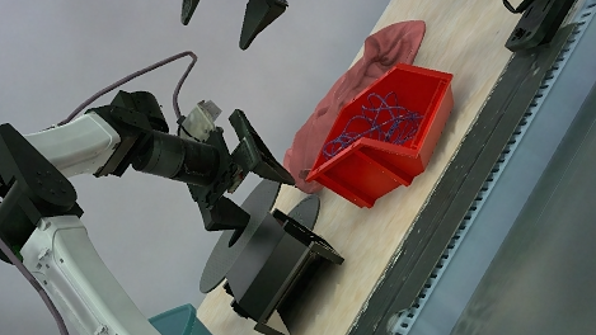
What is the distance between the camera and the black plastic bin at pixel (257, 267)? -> The black plastic bin at pixel (257, 267) lies at roughly 1.33 metres from the camera.
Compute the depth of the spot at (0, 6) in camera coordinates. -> Along the camera's viewing axis, the spot at (0, 6) is 1.82 metres out.
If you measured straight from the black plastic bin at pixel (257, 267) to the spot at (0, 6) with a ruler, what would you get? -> The actual distance between the black plastic bin at pixel (257, 267) and the spot at (0, 6) is close to 0.75 metres.
